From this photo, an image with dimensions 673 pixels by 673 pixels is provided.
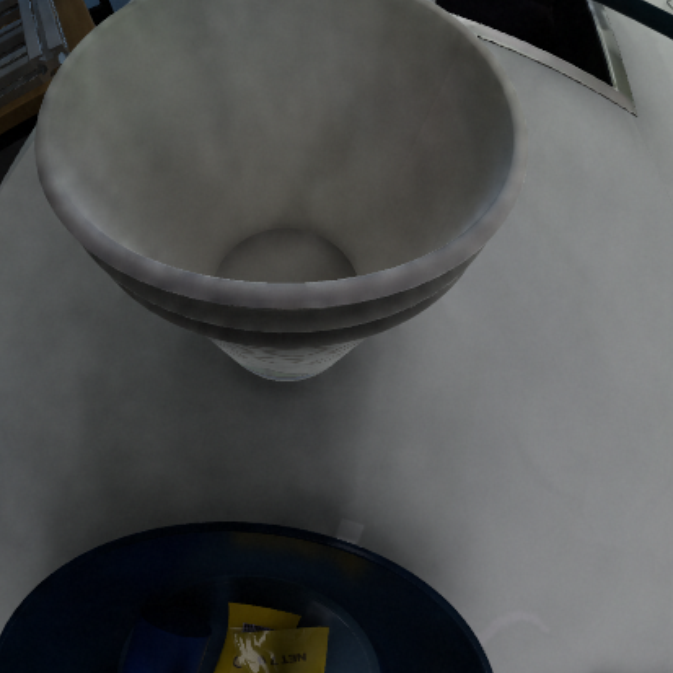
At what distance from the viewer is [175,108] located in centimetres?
10.5

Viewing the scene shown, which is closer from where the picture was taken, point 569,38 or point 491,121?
point 491,121

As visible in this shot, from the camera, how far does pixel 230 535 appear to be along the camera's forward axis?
4.38 inches

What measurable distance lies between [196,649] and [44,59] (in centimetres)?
51.4

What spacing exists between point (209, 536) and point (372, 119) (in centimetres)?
12.5

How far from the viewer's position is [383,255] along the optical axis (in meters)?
0.149

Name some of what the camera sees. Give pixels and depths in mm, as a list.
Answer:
- paper cup (367, 158): 132 mm

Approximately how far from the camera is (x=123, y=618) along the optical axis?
0.137m

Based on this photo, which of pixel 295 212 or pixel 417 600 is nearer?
pixel 417 600

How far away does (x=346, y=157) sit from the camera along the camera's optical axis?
13.7cm

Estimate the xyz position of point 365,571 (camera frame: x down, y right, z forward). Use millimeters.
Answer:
(67, 11, 119)

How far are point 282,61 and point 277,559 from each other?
150 millimetres

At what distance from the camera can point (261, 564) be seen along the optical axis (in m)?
0.143

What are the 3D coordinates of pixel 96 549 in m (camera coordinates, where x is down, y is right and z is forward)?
(0.059, -0.065, 0.101)

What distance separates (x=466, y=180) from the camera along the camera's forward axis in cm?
9.1

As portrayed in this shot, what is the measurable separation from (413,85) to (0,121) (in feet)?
1.545

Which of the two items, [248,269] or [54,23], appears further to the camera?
[54,23]

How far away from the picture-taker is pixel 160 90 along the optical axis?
0.097m
